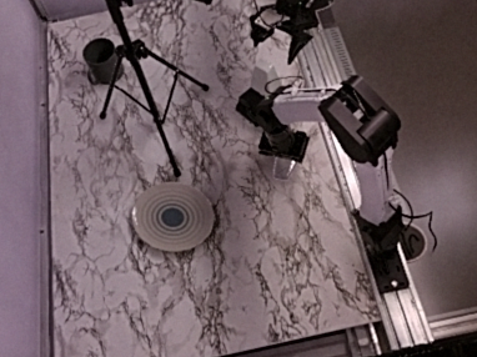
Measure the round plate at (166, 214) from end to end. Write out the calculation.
Real size ~ 20.1 cm
Endpoints: (131, 217), (213, 217)
Apparent size = 213 - 131 = 82 px
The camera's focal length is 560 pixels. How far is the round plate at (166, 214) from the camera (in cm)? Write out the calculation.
Depth = focal length * real size / apparent size = 560 * 20.1 / 82 = 137.3 cm
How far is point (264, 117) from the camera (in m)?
1.125
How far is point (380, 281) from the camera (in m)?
1.208
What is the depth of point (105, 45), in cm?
156.5
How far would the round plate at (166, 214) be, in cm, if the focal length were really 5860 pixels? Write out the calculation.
Depth = focal length * real size / apparent size = 5860 * 20.1 / 82 = 1436.4 cm
